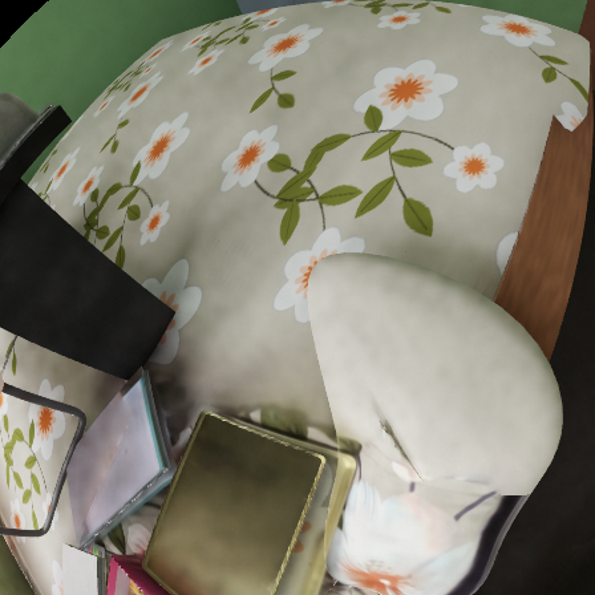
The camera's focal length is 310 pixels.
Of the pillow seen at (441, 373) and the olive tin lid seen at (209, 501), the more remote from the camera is the olive tin lid.
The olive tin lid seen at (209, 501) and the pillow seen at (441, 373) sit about 272 mm from each other.
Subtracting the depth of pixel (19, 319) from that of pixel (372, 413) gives -39 mm.
